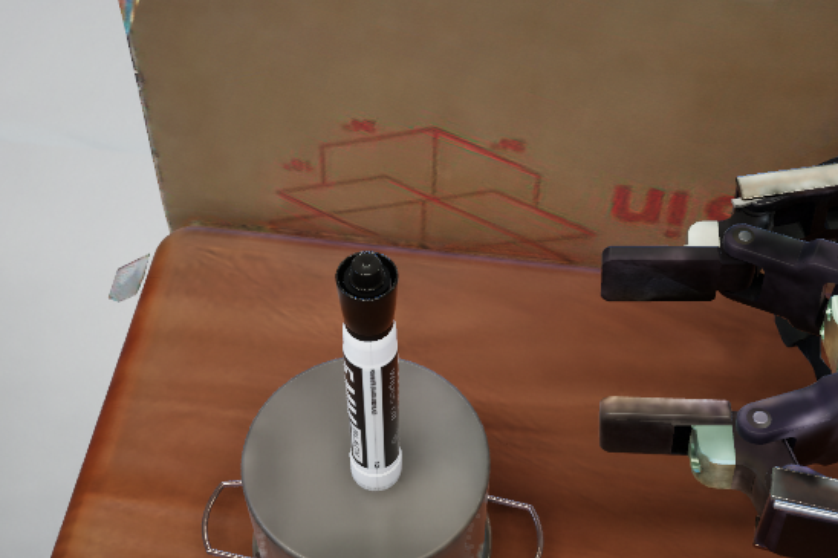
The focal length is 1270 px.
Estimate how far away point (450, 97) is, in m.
0.55
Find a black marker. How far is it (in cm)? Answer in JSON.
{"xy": [380, 360], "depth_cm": 38.9}
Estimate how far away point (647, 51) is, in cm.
51.6
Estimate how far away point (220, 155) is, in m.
0.60
